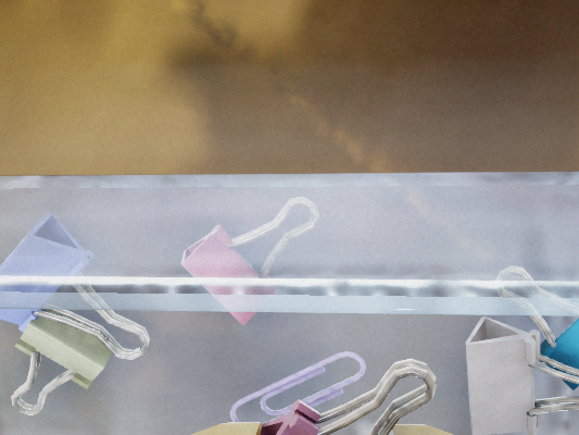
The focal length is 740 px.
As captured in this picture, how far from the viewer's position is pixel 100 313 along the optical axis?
131mm

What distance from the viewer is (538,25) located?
0.112 m

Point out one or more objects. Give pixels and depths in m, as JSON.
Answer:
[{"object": "pale green binder clip", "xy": [66, 338], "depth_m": 0.132}, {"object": "white binder clip", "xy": [503, 346], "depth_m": 0.122}, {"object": "lilac paper clip", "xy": [309, 401], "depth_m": 0.138}, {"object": "periwinkle binder clip", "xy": [20, 313], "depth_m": 0.131}]

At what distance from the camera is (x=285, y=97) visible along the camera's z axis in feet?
0.392

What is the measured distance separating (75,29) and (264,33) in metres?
0.030

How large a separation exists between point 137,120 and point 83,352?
4.2 centimetres

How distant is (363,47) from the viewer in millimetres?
115

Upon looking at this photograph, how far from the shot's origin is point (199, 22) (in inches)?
4.56

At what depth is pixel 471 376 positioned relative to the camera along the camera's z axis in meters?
0.125

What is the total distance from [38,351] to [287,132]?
62 mm

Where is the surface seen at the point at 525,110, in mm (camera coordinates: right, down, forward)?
(38, -17, 117)

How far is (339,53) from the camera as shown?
11.6 cm

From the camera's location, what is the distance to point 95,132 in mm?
125

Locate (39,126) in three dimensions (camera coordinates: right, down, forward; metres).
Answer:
(-0.042, -0.015, 0.125)

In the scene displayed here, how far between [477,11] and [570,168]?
30mm
